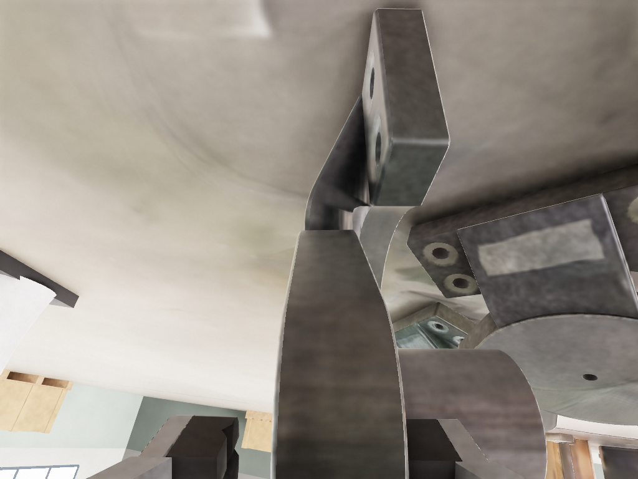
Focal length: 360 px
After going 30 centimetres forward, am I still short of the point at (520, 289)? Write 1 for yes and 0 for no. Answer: 0
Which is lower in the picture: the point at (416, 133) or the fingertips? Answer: The fingertips.
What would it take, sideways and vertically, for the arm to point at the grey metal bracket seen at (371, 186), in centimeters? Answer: Right: 1.9 centimetres, then up: 6.5 centimetres.
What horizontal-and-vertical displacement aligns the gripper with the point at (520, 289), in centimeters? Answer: Right: 12.0 centimetres, then up: 1.3 centimetres.
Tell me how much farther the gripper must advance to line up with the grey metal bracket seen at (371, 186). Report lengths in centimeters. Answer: 4.7 centimetres.
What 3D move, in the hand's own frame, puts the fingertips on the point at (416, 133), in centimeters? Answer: Right: 2.8 centimetres, then up: 7.7 centimetres, then forward: 1.7 centimetres.
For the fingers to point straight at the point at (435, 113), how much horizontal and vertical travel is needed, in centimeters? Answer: Right: 3.4 centimetres, then up: 8.3 centimetres.
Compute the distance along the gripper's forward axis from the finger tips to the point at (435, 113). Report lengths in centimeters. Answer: 2.1 centimetres.
